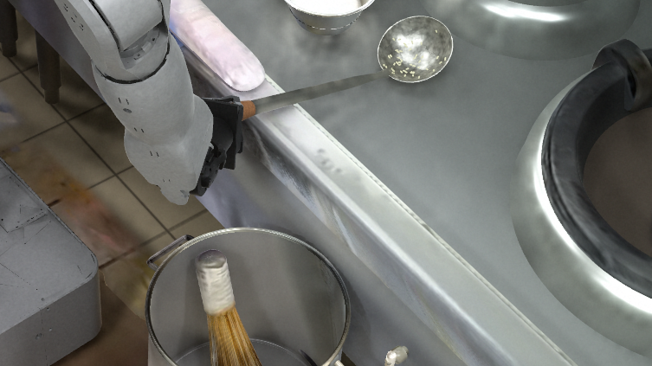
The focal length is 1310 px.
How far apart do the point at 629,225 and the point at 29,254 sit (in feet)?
3.66

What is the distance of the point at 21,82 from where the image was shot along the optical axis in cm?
310.3

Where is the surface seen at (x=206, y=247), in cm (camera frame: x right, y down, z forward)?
(-18.5, 9.9, 202.8)

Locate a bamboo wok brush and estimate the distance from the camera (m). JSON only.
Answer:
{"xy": [221, 317], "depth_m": 2.048}

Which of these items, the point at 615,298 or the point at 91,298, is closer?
the point at 615,298

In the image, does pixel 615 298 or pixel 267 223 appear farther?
pixel 267 223

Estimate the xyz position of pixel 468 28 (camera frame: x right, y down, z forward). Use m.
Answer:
(0.242, -0.261, 2.218)

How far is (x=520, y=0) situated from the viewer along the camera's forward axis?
216.9 centimetres

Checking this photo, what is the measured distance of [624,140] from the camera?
207.2 cm

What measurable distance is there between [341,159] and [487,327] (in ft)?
1.16

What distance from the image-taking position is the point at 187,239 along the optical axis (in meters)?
2.05

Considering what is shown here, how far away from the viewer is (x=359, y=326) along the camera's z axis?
203.1cm

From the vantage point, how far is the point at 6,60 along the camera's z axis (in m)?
3.15

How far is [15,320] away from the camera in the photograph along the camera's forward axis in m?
2.35

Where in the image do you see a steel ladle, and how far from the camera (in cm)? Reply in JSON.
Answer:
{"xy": [422, 50], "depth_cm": 218.2}

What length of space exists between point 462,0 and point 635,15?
323mm

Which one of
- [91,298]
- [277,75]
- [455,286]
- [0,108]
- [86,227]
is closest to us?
[455,286]

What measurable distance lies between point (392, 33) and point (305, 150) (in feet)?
1.08

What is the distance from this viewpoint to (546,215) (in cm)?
189.3
